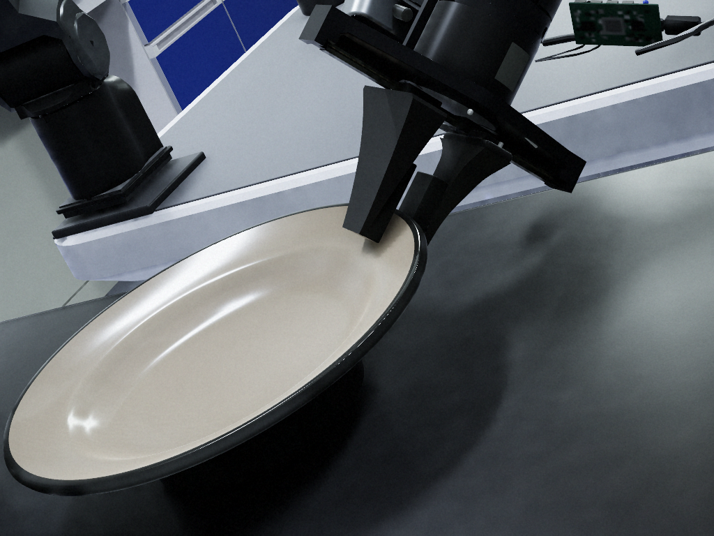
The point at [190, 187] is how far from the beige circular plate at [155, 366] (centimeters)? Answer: 43.8 cm.
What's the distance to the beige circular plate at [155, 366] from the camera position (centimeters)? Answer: 69.0 cm.
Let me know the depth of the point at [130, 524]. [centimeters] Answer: 61.9 cm.
